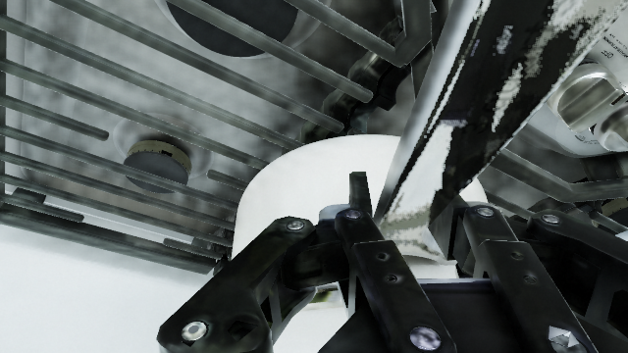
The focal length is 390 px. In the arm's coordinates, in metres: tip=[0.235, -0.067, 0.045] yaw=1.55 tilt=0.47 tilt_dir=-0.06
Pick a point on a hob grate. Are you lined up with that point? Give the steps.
Hob grate: pixel (362, 75)
Going straight down, the gripper lands at: (372, 50)
Error right in the image ≈ -0.003 m
Error up in the image ≈ -0.028 m
Image right, in the arm's axes = (cos(yaw), sin(yaw)) = (cos(1.55), sin(1.55)) = (0.021, 1.000)
Image up, in the arm's axes = (-sin(yaw), cos(yaw)) = (-1.000, 0.021)
Move = error right × image right + error up × image up = -0.003 × (0.021, 1.000) + (-0.028) × (-1.000, 0.021) = (0.028, -0.004) m
Target = tip + move = (0.235, -0.067) + (0.028, -0.004) = (0.263, -0.071) m
Length of the move = √(0.028² + (-0.004)²) = 0.028 m
Lined up (within 0.02 m)? 0.028 ≥ 0.02, so no
